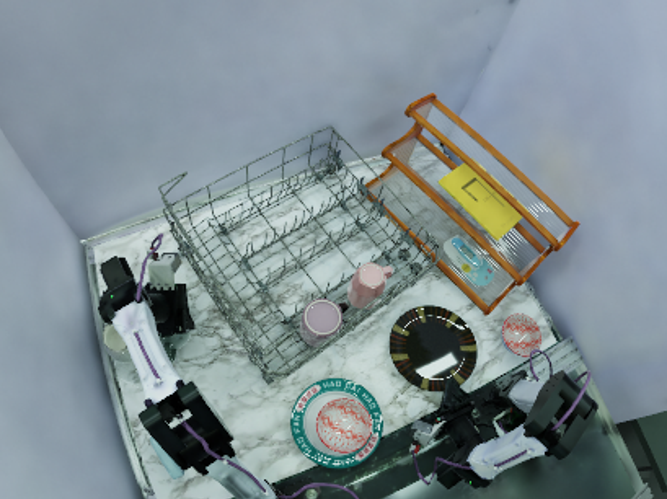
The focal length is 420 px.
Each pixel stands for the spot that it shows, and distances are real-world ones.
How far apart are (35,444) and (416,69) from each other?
1.139 meters

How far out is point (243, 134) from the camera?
998 millimetres

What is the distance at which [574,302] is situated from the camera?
3.339ft

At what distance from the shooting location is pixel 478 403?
0.931m

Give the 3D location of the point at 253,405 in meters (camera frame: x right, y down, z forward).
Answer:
(-0.185, 0.345, 0.888)

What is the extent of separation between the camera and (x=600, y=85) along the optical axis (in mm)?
745

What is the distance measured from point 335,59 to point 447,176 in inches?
16.38

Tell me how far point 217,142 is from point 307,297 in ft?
1.442

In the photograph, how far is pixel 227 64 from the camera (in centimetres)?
79.5

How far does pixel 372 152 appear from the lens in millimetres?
1271

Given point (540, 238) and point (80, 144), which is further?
point (540, 238)

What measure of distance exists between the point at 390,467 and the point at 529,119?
0.934 meters

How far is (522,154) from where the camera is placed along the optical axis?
3.455 ft

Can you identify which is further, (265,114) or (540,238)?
(540,238)

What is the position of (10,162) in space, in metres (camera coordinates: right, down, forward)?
(-0.661, -0.175, 0.669)

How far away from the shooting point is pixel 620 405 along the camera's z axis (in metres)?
0.920

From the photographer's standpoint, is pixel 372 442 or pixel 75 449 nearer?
pixel 75 449
